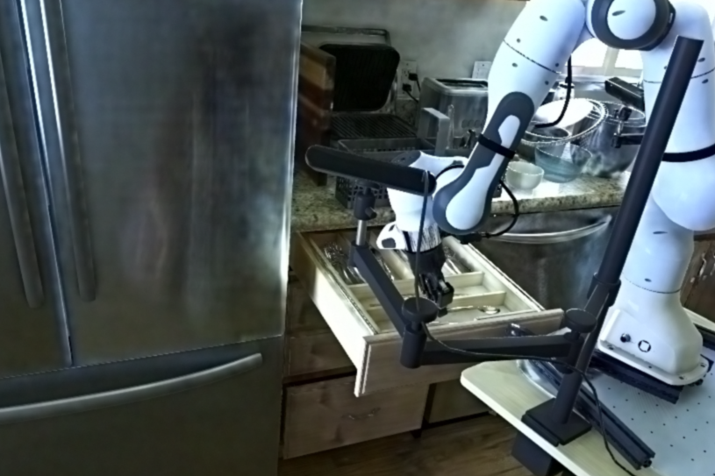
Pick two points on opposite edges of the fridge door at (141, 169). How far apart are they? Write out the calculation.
Physical size ≈ 44.3 cm
Edge pixels: (43, 169), (292, 169)
Size in the image = 292 - 43 = 249 px
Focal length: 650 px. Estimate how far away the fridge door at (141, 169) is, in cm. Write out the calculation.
Distance = focal length * physical size / size in the image = 650 * 44.3 / 249 = 115.6 cm
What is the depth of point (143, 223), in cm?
123.8
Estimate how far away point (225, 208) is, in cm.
129.5
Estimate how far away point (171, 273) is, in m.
1.32
